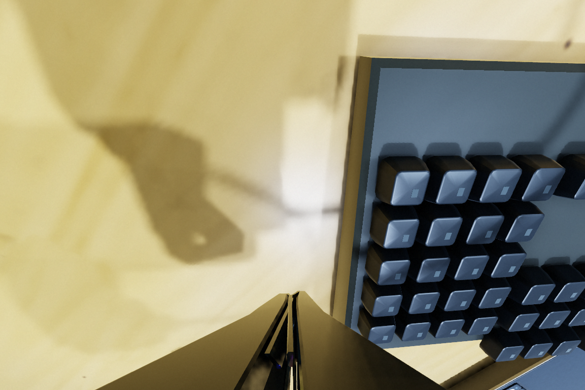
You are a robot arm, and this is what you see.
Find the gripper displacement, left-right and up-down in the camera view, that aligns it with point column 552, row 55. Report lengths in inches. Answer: Right 4.4 in, up 4.0 in.
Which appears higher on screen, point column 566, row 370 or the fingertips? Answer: The fingertips.
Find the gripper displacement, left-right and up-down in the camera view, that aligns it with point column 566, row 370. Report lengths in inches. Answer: Right 8.9 in, down 4.6 in.
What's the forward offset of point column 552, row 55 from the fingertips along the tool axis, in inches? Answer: Approx. 1.6 in.
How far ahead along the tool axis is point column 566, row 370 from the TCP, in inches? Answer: Approx. 3.4 in.
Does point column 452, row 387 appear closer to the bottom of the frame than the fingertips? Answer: Yes.
